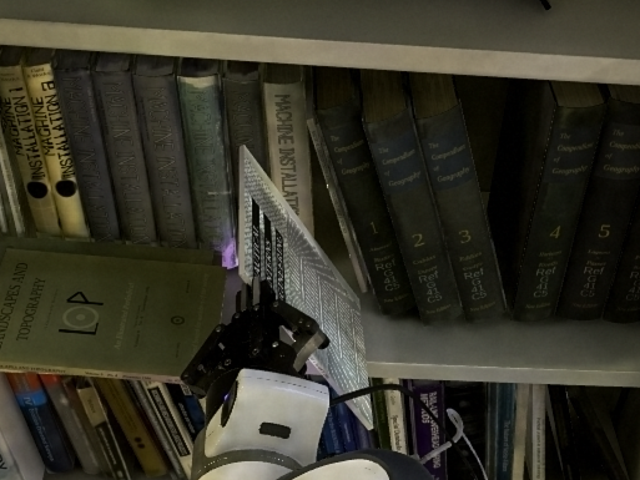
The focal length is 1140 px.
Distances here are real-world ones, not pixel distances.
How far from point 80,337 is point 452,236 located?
391 mm

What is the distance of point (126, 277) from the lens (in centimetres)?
119.7

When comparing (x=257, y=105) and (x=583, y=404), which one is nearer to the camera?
(x=257, y=105)

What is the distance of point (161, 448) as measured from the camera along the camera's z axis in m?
1.50

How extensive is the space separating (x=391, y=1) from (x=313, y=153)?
411 mm

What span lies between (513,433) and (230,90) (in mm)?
646

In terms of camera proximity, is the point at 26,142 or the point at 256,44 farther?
the point at 26,142

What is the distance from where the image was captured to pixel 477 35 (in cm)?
97.8

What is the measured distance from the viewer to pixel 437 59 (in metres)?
0.97

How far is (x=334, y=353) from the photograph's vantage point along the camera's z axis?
1.08 metres

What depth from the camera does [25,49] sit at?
3.751ft

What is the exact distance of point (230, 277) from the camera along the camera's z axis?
128.8cm

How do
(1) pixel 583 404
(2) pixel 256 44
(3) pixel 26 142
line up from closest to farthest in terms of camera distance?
(2) pixel 256 44 → (3) pixel 26 142 → (1) pixel 583 404

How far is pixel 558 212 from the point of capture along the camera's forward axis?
1163mm

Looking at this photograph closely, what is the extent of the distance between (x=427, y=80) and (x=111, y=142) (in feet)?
1.09

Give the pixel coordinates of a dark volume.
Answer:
[554,181]

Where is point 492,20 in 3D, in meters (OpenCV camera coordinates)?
(0.150, -0.192, 0.999)

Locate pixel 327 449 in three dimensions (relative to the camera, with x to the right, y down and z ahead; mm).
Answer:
(10, 274, 1480)
